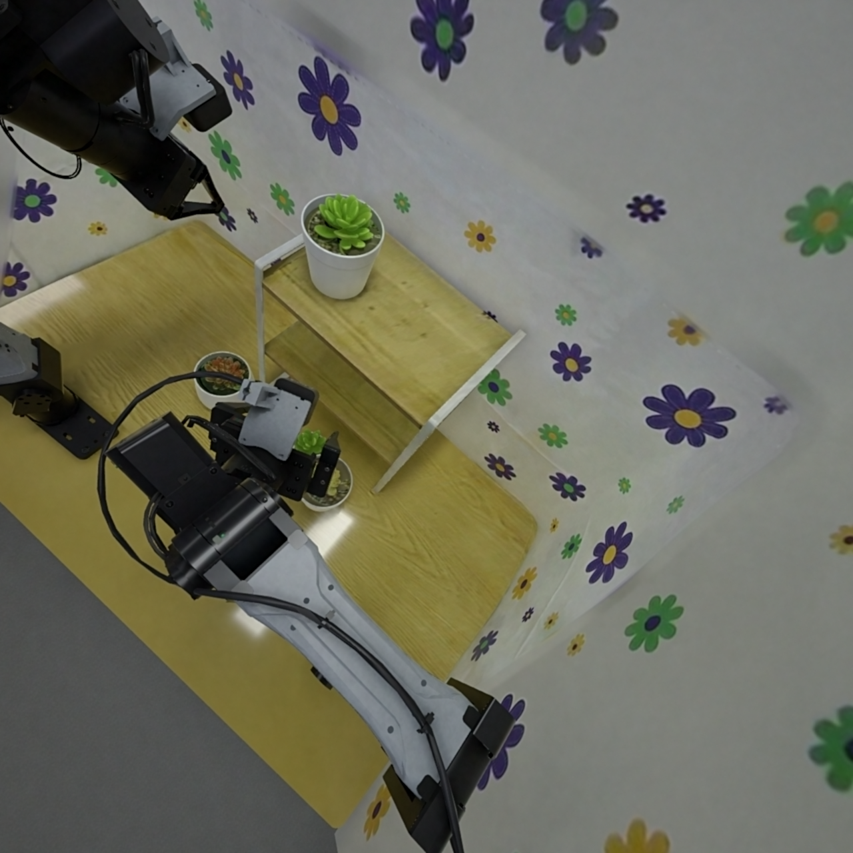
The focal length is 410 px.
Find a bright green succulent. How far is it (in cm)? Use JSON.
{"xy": [341, 262], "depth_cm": 45.2}
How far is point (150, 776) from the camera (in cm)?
108.2
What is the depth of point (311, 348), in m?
0.68
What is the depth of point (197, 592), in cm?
27.7
